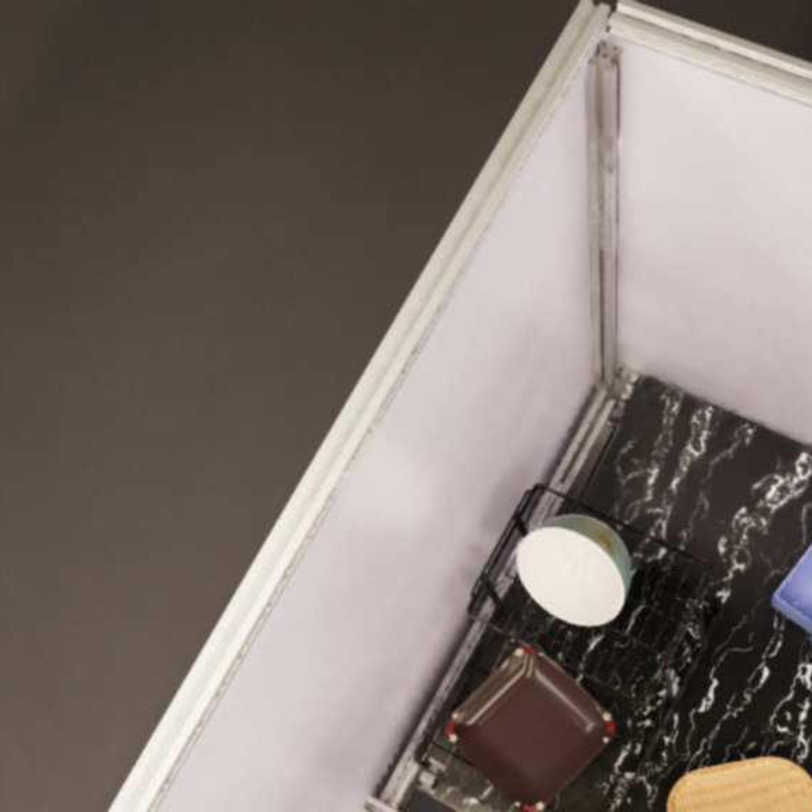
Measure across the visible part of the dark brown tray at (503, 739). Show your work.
Actual size: about 18.5 cm
Opposite edges: (483, 681), (577, 775)
Size in pixels = sqrt((577 - 483)^2 + (775 - 681)^2) = 133 px
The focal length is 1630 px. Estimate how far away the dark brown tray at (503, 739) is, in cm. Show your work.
Depth = focal length * actual size / size in pixels = 1630 * 18.5 / 133 = 226.7 cm
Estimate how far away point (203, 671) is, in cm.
143.9
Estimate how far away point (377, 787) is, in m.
2.361
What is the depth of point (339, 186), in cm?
350.7
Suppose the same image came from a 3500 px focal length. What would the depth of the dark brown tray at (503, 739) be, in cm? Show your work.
Depth = focal length * actual size / size in pixels = 3500 * 18.5 / 133 = 486.8 cm
